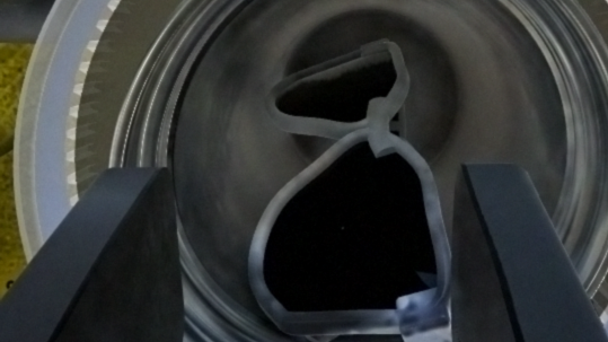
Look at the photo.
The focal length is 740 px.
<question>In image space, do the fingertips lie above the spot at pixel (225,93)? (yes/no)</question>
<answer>No.</answer>
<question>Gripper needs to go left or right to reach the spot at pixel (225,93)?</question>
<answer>left</answer>
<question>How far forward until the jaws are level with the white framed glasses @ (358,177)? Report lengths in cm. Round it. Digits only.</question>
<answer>9</answer>
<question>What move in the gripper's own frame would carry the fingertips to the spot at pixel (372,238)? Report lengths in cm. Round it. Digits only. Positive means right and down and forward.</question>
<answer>[1, 4, 7]</answer>
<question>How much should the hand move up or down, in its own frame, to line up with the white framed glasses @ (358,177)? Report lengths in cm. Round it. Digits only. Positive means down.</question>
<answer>4</answer>
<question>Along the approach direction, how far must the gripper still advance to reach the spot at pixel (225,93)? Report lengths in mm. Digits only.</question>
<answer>108</answer>
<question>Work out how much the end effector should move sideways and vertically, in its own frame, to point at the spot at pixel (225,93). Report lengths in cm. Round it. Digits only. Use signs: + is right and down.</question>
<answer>[-3, 2]</answer>
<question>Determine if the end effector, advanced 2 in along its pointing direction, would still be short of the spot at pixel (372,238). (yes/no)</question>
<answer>Yes.</answer>
